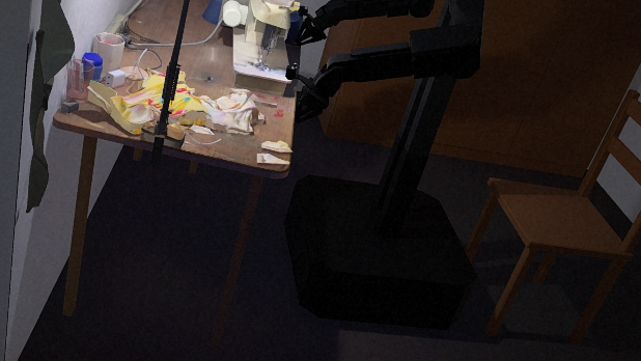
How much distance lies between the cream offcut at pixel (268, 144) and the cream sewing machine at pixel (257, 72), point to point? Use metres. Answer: ~0.36 m.
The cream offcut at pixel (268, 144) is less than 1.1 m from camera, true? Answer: No.
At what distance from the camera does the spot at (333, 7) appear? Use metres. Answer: ~2.72 m.
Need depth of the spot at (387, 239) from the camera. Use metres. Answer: ~2.78 m.
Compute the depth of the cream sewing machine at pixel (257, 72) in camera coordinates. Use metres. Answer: ~2.35 m.
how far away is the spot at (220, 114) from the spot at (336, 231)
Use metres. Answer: ~0.81 m.
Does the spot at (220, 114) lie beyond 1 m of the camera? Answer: Yes.
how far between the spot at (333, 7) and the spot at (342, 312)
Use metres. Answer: ~1.07 m.
